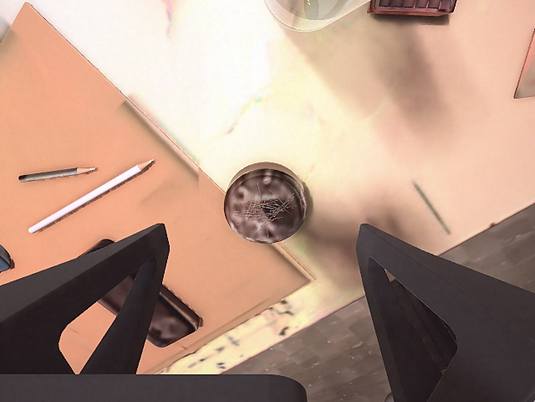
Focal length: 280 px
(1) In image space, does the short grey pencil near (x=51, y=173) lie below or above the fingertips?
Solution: The short grey pencil near (x=51, y=173) appears above the fingertips in the frame.
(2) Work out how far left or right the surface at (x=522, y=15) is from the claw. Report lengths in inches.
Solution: Best guess: 8.2 inches right.
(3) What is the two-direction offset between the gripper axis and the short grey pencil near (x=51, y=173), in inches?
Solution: To center the short grey pencil near (x=51, y=173) on the tool axis, the gripper moves 8.5 inches left and 1.9 inches down.
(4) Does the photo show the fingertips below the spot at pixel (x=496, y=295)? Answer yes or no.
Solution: No.
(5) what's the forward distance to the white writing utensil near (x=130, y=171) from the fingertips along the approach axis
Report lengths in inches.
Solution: Looks like 6.4 inches.
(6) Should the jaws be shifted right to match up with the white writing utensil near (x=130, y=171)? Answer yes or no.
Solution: No.
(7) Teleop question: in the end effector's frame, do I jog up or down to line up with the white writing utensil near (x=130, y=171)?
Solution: For pointing at the white writing utensil near (x=130, y=171), the required vertical shift in the gripper's frame is down.
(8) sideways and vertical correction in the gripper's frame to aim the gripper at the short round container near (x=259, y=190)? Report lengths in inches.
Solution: The gripper should go 0.2 inches left and 2.2 inches down.
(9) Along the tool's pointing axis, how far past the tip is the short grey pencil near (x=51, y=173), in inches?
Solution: Close to 6.4 inches.
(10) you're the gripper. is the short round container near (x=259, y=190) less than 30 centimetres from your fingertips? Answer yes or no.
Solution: Yes.
